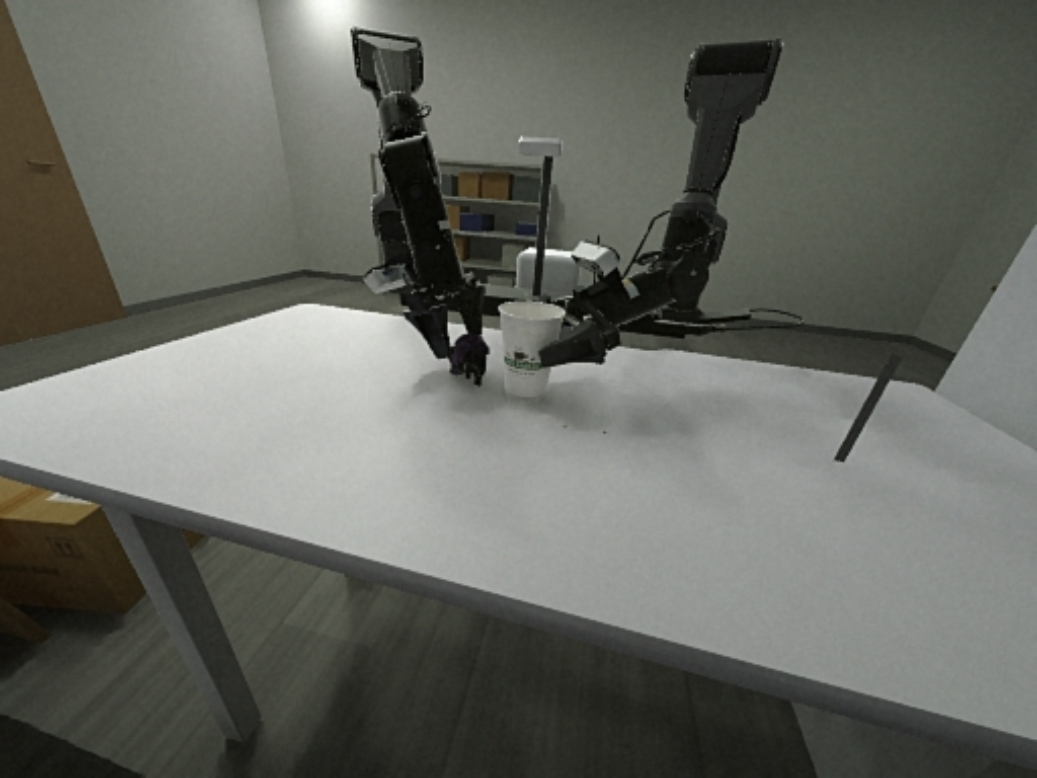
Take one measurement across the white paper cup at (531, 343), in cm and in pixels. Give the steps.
True size ≈ 13.5 cm
Edge pixels: (531, 302), (531, 400)
Size in the image = 400 - 302 = 98 px
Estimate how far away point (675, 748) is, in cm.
77.8
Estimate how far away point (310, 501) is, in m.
0.320
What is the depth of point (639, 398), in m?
0.542
